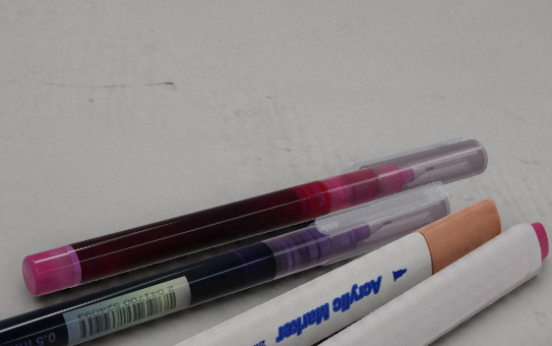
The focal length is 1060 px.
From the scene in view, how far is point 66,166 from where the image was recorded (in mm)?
294

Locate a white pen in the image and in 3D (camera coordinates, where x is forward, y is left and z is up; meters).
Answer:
[481, 285], at (0.263, -0.051, -0.028)

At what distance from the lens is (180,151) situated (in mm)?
310

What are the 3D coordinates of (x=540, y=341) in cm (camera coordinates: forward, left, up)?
(26.3, -6.5, -4.2)

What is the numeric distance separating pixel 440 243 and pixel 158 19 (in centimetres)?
15.5

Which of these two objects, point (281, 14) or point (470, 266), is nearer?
point (470, 266)

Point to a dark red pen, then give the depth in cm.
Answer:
(169, 241), 25.9 cm

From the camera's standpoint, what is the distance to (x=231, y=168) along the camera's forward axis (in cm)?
30.6

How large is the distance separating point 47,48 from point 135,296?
0.138 metres

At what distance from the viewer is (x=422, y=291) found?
0.250 meters

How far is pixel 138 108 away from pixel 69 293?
3.56 inches

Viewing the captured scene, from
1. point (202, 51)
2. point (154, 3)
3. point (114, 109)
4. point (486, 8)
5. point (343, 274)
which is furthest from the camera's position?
point (486, 8)

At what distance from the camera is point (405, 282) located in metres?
0.264

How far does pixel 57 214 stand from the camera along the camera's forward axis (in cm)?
27.5

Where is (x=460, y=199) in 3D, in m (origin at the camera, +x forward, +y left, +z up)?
(0.311, -0.054, -0.008)

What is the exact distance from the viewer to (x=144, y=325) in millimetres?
245

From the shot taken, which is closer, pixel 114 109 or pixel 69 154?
pixel 69 154

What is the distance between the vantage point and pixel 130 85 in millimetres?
337
